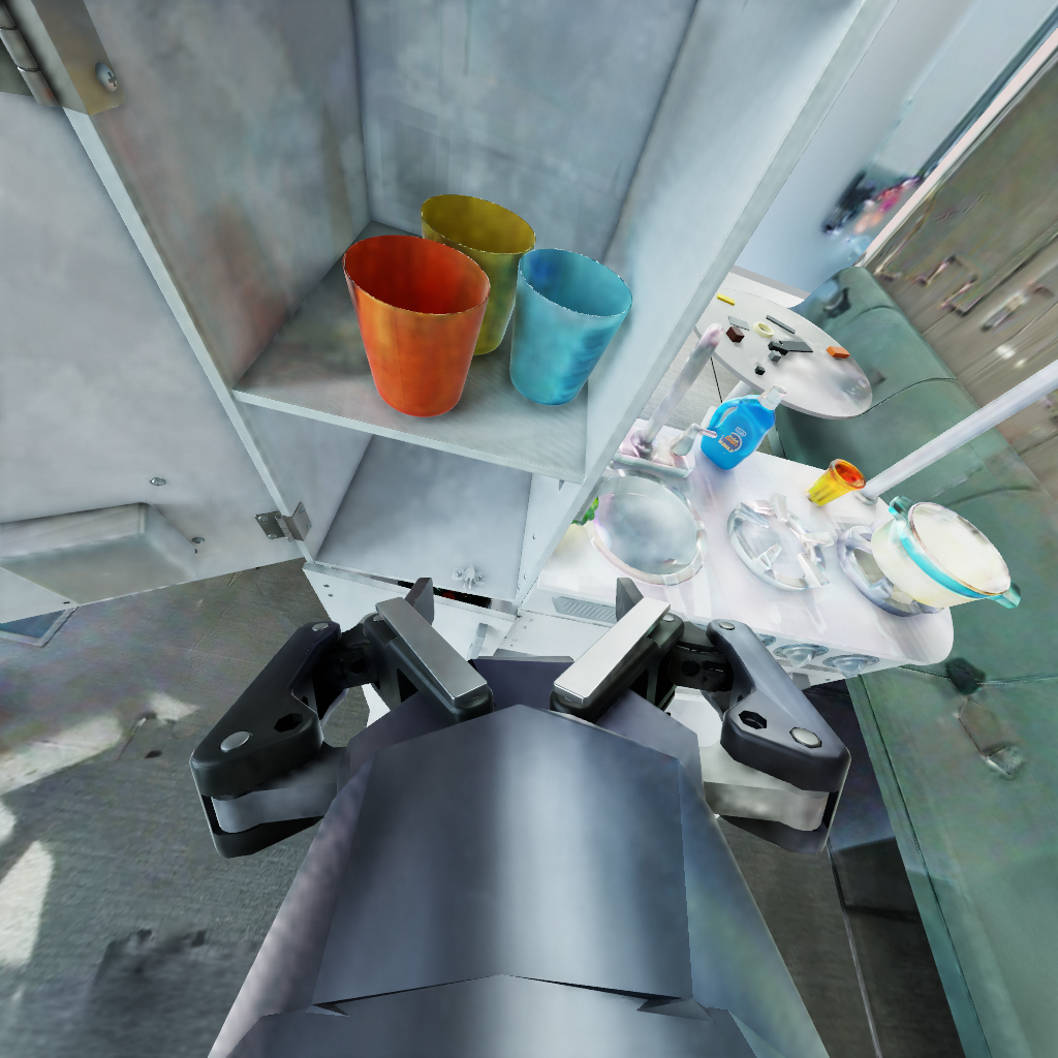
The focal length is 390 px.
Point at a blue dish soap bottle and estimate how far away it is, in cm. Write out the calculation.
Location: (741, 430)
Opposite edges: (708, 459), (760, 403)
Span in pixels = √((760 - 708)² + (459 - 403)²) = 76 px
Actual span ≈ 9.9 cm
Depth = focal length · actual span / span in pixels = 390 · 9.9 / 76 = 50.8 cm
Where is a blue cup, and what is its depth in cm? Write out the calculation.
Location: (555, 368)
Opposite edges: (513, 323), (615, 333)
Span in pixels = √((615 - 513)² + (333 - 323)²) = 102 px
Actual span ≈ 6.9 cm
Depth = focal length · actual span / span in pixels = 390 · 6.9 / 102 = 26.4 cm
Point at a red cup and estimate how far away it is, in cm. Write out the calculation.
Location: (436, 330)
Opposite edges: (361, 337), (486, 304)
Span in pixels = √((486 - 361)² + (337 - 304)²) = 129 px
Actual span ≈ 7.4 cm
Depth = focal length · actual span / span in pixels = 390 · 7.4 / 129 = 22.4 cm
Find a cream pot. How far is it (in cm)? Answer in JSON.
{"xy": [941, 567], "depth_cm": 43.7}
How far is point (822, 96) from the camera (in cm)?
11.9
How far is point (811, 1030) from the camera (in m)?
0.041
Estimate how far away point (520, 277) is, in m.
0.241
